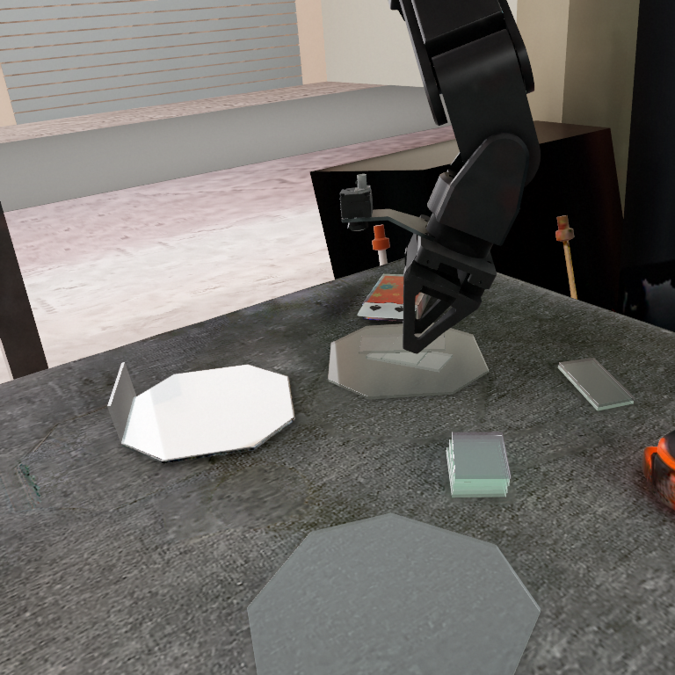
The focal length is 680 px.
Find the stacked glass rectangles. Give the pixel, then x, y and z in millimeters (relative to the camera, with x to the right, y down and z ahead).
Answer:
(491, 464), at (102, 84, 452)

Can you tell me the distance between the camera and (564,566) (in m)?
0.39

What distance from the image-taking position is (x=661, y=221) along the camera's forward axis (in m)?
1.69

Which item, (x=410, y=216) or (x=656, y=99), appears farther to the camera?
(x=656, y=99)

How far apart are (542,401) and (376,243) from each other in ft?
3.47

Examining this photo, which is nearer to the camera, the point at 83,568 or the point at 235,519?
the point at 83,568

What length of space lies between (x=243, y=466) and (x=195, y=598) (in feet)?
0.41

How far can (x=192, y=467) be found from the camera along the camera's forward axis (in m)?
0.51

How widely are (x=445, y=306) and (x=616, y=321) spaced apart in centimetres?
18.6

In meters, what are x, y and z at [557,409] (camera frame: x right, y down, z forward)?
(0.174, 0.057, 0.543)

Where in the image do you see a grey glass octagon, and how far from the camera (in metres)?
[344,351], 0.655 metres

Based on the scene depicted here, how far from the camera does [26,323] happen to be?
35.04 inches

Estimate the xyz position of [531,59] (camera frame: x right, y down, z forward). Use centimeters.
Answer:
(60.5, -86.8, 213.7)

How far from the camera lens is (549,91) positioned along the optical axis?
2115 millimetres

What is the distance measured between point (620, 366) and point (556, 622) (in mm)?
300

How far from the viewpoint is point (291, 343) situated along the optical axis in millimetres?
688

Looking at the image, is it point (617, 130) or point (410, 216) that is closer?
point (410, 216)

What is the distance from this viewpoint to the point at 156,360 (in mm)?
675

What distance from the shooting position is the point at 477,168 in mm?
517
